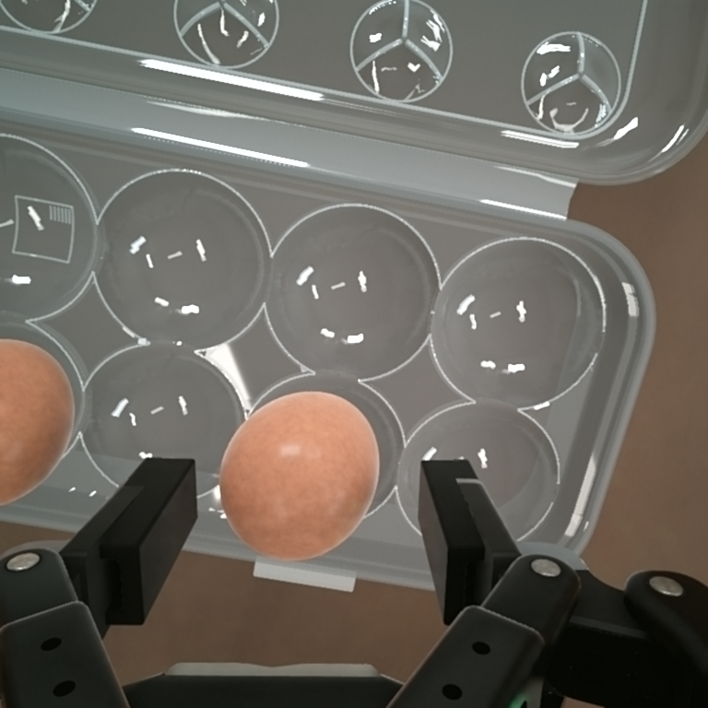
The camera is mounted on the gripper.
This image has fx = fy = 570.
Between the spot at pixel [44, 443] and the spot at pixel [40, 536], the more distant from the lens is the spot at pixel [40, 536].
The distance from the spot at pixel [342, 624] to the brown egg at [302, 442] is one hundred seven millimetres.
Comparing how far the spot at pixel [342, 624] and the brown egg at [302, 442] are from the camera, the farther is the spot at pixel [342, 624].
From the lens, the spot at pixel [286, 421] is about one hundred thirty-eight millimetres away.
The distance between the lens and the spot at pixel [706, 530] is one hundred ninety-nine millimetres.
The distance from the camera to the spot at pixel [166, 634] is two hundred eight millimetres.
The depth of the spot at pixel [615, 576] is two hundred three millimetres.
